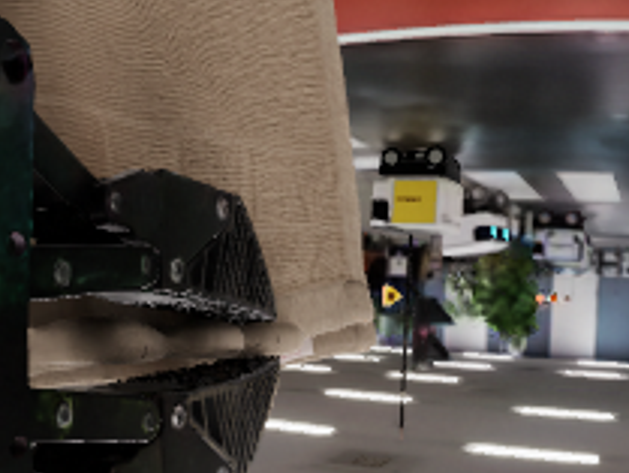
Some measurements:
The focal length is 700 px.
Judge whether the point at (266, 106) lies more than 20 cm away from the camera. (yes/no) yes
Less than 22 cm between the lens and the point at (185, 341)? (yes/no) yes
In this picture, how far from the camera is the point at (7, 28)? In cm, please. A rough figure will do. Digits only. 8
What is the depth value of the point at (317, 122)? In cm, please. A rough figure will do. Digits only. 28
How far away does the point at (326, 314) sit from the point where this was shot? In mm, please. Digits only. 255
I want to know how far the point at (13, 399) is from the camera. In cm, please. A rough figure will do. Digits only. 8
